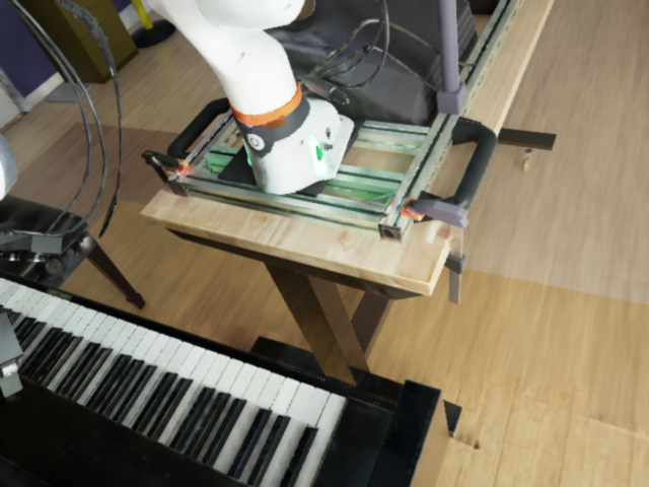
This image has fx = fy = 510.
The spot at pixel (x=223, y=227) is how far from the camera?
A) 0.93 meters B) 1.95 meters
Answer: A
How far away from the viewer does the spot at pixel (x=46, y=472) sit?
A) 0.34 meters B) 0.81 meters C) 0.22 meters D) 0.52 meters
Answer: D
Tell me which of the spot at pixel (x=563, y=309) and the spot at pixel (x=645, y=414) is more distant from the lens.
A) the spot at pixel (x=645, y=414) B) the spot at pixel (x=563, y=309)
Answer: B
Farther one, the spot at pixel (x=514, y=314) or the spot at pixel (x=389, y=251)?
A) the spot at pixel (x=514, y=314) B) the spot at pixel (x=389, y=251)
Answer: A
What's the distance to the spot at pixel (x=482, y=391) from the camera position?
A) 1.38 meters B) 4.82 meters C) 9.01 meters D) 2.58 meters
Answer: A
